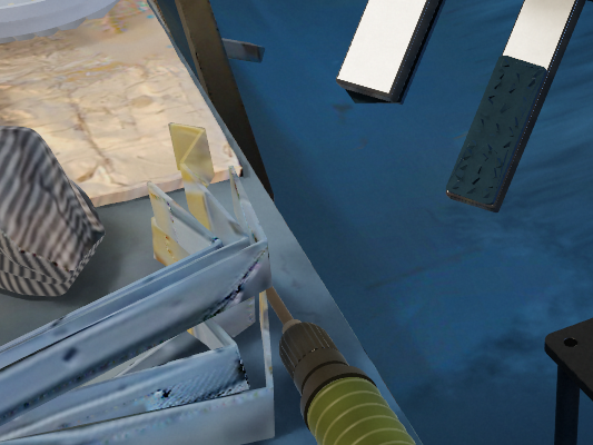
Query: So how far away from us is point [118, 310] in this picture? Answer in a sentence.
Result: From the viewpoint of this photo, point [118, 310] is 66.8 cm away.
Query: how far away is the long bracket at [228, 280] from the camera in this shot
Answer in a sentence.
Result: The estimated depth of the long bracket at [228, 280] from the camera is 69.7 cm.
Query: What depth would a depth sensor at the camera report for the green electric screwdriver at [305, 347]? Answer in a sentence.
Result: Relative to the camera, the green electric screwdriver at [305, 347] sits at a depth of 70.9 cm.
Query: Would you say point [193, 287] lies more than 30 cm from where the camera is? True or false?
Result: true
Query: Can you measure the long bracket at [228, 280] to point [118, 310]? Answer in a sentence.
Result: Point [118, 310] lies at a distance from the long bracket at [228, 280] of about 5.1 cm.
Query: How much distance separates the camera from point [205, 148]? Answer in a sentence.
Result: Along the camera's viewing axis, point [205, 148] is 74.5 cm out.
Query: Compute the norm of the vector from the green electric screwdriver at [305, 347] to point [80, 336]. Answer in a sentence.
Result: In the real scene, the green electric screwdriver at [305, 347] and point [80, 336] are separated by 9.8 cm, point to point.
